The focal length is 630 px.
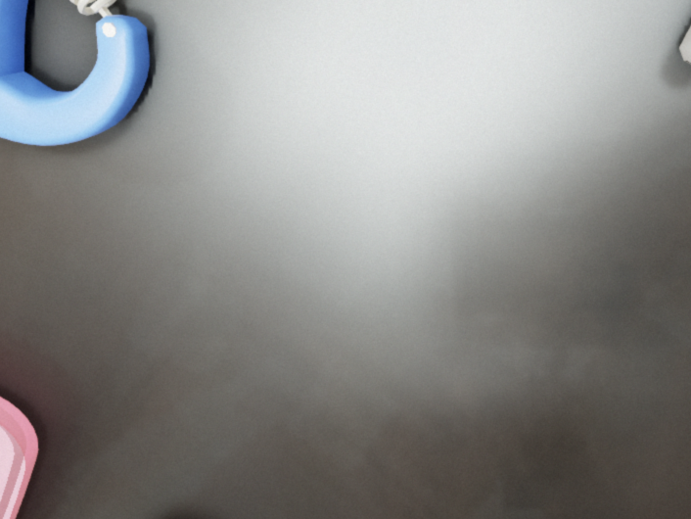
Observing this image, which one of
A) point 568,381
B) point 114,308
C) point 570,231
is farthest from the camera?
point 114,308

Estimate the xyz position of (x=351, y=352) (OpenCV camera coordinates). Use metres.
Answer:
(0.003, 0.041, 0.278)

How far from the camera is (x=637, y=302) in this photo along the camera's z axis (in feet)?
0.80

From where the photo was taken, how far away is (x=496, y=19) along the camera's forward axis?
21.6 centimetres

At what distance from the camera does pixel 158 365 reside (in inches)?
11.86

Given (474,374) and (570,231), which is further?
(474,374)

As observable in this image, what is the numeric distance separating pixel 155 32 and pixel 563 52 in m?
0.14

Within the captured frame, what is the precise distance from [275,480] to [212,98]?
184 mm

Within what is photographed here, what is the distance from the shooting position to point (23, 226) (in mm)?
284

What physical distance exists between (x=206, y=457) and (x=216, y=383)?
0.156ft

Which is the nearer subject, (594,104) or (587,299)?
(594,104)

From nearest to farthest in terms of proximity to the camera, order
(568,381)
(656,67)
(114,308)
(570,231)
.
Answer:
1. (656,67)
2. (570,231)
3. (568,381)
4. (114,308)

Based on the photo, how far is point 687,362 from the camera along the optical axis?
9.79 inches

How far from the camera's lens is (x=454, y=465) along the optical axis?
293mm

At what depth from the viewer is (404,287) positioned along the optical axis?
261mm

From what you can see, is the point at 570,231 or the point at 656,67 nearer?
the point at 656,67

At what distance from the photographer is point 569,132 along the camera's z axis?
0.736 ft

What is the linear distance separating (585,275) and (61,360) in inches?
9.42

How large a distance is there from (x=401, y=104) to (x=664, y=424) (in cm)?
18.0

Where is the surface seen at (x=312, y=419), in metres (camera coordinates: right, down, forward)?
(-0.015, 0.076, 0.298)

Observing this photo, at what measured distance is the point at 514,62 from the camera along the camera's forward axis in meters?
0.22

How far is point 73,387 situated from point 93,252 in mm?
75

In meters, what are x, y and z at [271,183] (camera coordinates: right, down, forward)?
(-0.027, -0.028, 0.255)
